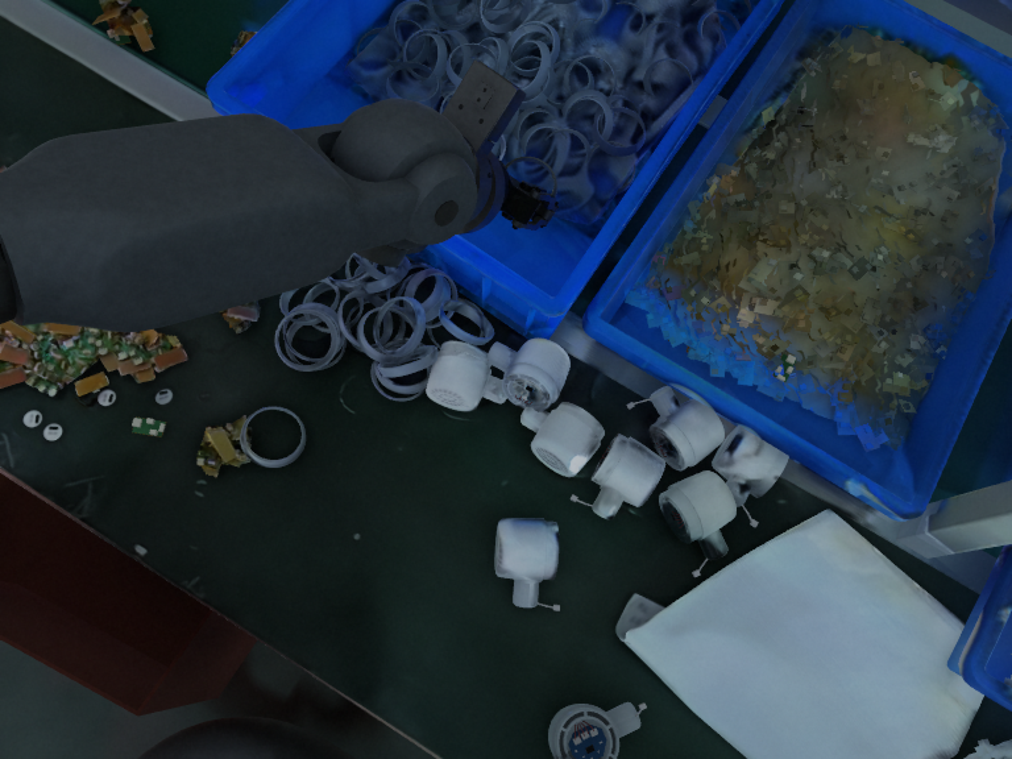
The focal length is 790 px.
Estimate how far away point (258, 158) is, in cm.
43.1
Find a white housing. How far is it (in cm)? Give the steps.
Position in the image: (459, 378)
Edge pixels: (430, 368), (501, 388)
Apparent size = √((501 - 430)² + (388 - 368)²) = 74 px
True size ≈ 7.5 cm
Distance from the camera = focal length · true size / apparent size = 790 · 7.5 / 74 = 80.1 cm
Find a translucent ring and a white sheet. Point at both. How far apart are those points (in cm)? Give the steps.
Translucent ring: pixel (419, 315), depth ≈ 77.4 cm
White sheet: pixel (775, 680), depth ≈ 75.5 cm
Difference across the image ≈ 49.2 cm
Depth difference = 77.4 - 75.5 = 1.9 cm
Straight-line distance = √(difference across the image² + depth difference²) = √(49.2² + 1.9²) = 49.2 cm
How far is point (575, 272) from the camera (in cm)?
73.6
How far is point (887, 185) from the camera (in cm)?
88.6
